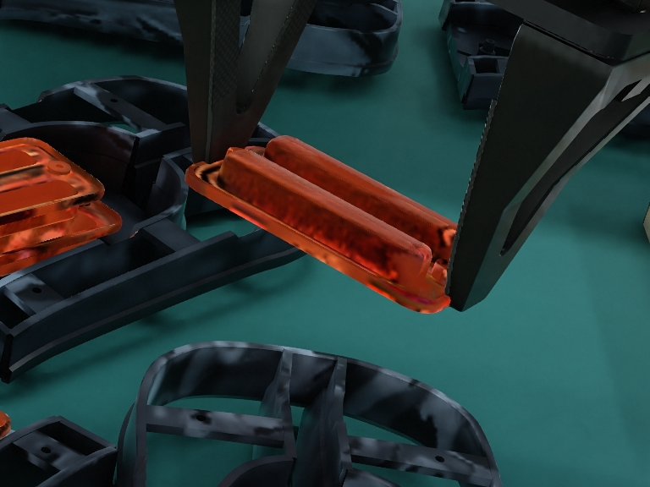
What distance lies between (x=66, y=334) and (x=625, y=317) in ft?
0.699

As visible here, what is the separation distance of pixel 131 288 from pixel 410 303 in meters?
0.139

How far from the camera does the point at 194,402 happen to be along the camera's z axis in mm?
514

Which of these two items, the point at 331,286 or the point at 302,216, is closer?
the point at 302,216

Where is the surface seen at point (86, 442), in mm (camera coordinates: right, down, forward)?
(-58, 49, 453)

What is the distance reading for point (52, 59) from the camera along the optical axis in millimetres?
685

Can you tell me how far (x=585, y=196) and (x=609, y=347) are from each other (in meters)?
0.113

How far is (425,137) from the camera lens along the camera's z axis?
713mm

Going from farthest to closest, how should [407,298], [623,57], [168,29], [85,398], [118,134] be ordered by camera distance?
[168,29] > [118,134] > [85,398] > [407,298] > [623,57]

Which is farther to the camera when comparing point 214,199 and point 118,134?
point 118,134

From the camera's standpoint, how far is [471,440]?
486 millimetres

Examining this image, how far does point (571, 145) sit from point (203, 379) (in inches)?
5.45

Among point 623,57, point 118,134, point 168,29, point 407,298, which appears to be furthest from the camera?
point 168,29

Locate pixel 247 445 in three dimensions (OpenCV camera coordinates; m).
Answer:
(-0.021, 0.055, 0.502)

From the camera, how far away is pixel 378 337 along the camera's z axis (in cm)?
57.1

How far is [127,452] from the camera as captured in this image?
0.452 m

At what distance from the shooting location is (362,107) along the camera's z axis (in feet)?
2.367

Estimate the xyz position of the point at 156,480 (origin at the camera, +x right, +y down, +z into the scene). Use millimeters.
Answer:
(-44, 62, 478)

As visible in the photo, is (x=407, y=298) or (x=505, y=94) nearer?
(x=505, y=94)

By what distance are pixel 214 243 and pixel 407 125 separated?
0.640ft

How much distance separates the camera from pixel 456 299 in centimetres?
40.4

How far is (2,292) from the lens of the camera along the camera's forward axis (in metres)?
0.498
